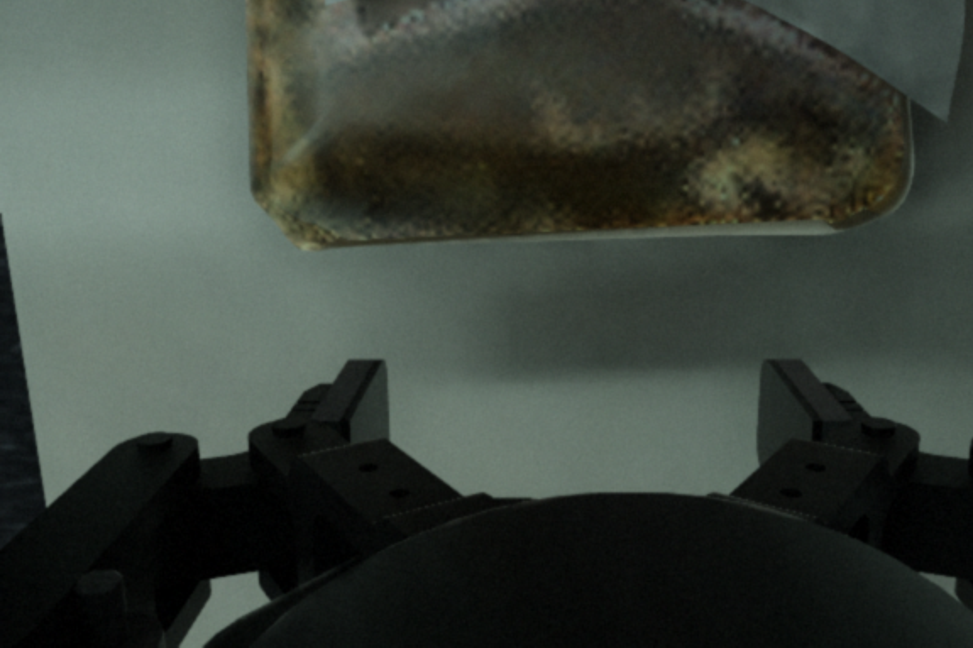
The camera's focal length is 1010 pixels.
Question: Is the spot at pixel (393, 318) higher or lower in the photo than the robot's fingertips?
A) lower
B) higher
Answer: B

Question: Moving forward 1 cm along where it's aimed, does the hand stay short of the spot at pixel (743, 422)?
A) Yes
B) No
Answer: A

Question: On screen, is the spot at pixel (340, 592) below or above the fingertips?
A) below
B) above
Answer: A

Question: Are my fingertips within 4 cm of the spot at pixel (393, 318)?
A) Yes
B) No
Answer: B

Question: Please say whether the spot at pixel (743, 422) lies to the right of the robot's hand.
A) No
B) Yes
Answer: B

